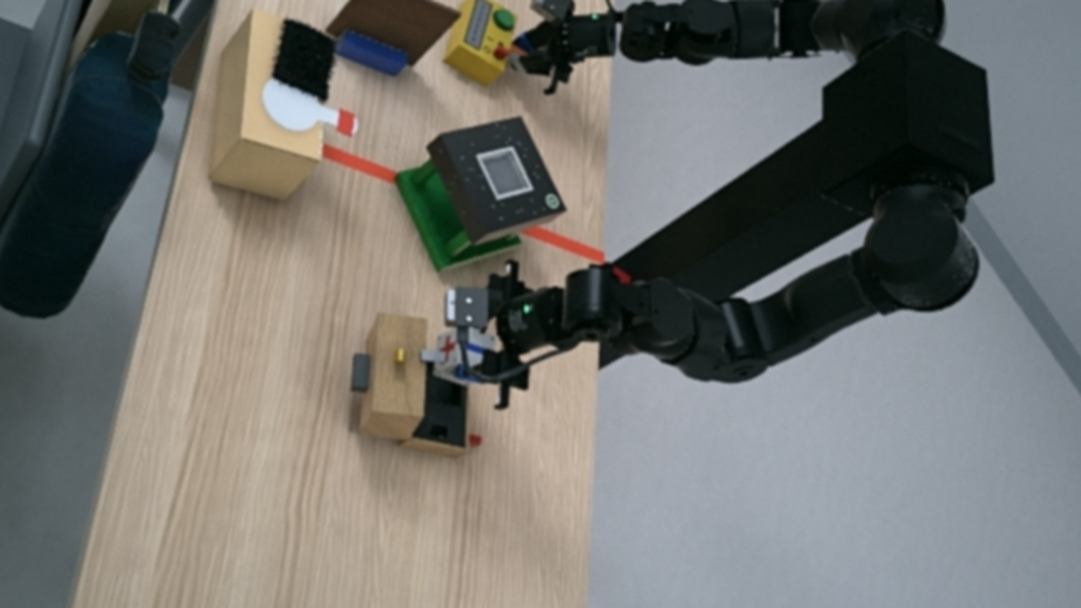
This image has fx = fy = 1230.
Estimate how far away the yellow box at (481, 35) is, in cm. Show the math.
True size ≈ 11.3 cm
Opposite edges: (469, 77), (493, 0)
Apparent size = √((493 - 469)² + (77 - 0)²) = 81 px
Distance from the camera = focal length × true size / apparent size = 1230 × 11.3 / 81 = 171.6 cm
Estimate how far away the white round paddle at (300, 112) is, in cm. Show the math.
True size ≈ 10.6 cm
Opposite edges: (262, 97), (352, 133)
Apparent size = √((352 - 262)² + (133 - 97)²) = 97 px
Distance from the camera = focal length × true size / apparent size = 1230 × 10.6 / 97 = 134.4 cm
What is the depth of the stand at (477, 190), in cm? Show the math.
True size ≈ 17.2 cm
Opposite edges: (413, 220), (543, 160)
Apparent size = √((543 - 413)² + (220 - 160)²) = 143 px
Distance from the camera = focal length × true size / apparent size = 1230 × 17.2 / 143 = 147.9 cm
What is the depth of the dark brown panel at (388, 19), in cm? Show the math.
True size ≈ 12.5 cm
Opposite edges: (347, 2), (437, 41)
Apparent size = √((437 - 347)² + (41 - 2)²) = 98 px
Distance from the camera = focal length × true size / apparent size = 1230 × 12.5 / 98 = 156.9 cm
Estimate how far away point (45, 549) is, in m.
1.854
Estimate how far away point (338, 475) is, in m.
1.309
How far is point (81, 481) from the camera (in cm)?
192.2
